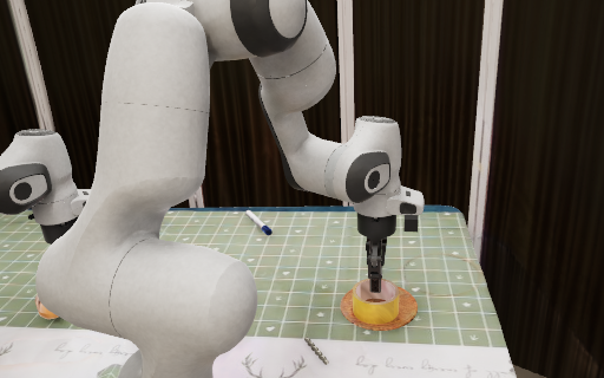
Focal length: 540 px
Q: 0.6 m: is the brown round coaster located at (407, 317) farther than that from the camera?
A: Yes
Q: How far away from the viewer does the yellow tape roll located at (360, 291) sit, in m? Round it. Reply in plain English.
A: Somewhere near 1.1 m.
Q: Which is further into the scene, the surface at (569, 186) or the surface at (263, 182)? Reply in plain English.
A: The surface at (263, 182) lies farther out.
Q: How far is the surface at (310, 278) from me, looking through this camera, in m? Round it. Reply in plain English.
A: 1.2 m from the camera.
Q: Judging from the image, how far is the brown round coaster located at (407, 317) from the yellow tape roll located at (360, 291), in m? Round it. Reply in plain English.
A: That's roughly 0.1 m.
